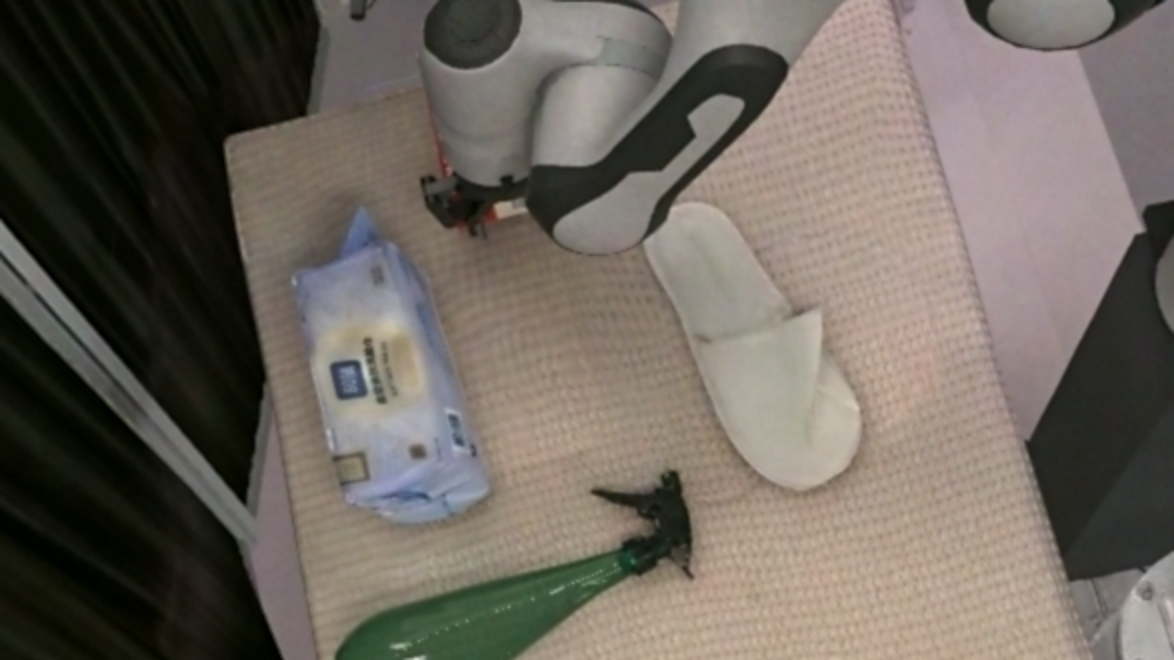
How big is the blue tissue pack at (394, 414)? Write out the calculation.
Real size ≈ 23.4 cm
Opposite edges: (344, 242), (425, 519)
Size in pixels = √((425 - 344)² + (519 - 242)²) = 289 px
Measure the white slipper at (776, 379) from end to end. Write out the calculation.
Real size ≈ 26.8 cm
Opposite edges: (698, 202), (822, 483)
Size in pixels = √((822 - 698)² + (483 - 202)²) = 307 px
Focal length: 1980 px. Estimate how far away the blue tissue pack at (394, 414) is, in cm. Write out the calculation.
Depth = focal length · real size / size in pixels = 1980 · 23.4 / 289 = 160.3 cm
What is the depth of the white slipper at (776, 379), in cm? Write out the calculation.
Depth = focal length · real size / size in pixels = 1980 · 26.8 / 307 = 172.8 cm
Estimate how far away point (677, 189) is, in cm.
133.8
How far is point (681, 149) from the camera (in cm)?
128.9
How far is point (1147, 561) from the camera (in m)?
2.238
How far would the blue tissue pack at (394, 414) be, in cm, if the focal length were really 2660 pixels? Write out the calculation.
Depth = focal length · real size / size in pixels = 2660 · 23.4 / 289 = 215.4 cm
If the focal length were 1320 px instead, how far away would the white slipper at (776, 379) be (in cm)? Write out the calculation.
Depth = focal length · real size / size in pixels = 1320 · 26.8 / 307 = 115.2 cm
